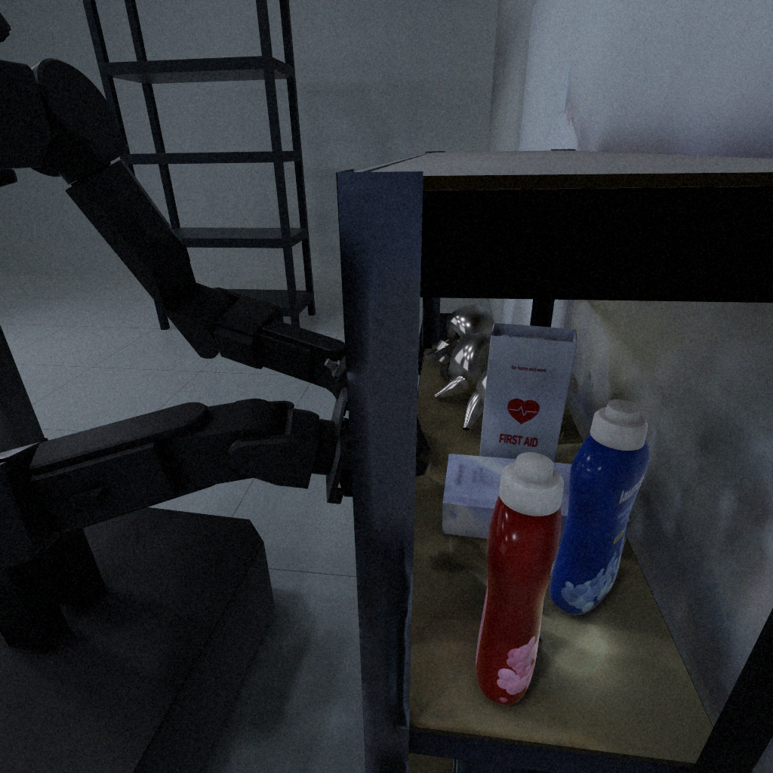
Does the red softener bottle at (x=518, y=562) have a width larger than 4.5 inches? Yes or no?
no

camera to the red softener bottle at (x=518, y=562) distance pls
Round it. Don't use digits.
fourteen inches

